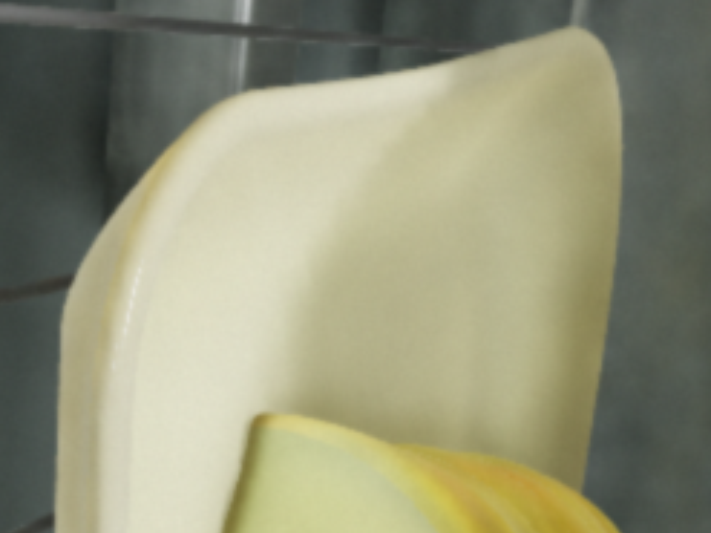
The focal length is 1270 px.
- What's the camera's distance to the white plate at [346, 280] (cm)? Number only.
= 12.6
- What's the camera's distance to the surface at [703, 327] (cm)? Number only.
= 30.1
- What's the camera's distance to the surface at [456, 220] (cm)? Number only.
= 15.9
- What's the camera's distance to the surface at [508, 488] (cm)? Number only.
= 13.5
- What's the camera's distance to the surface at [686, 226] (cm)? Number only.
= 30.0
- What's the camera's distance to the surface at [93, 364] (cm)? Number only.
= 6.2
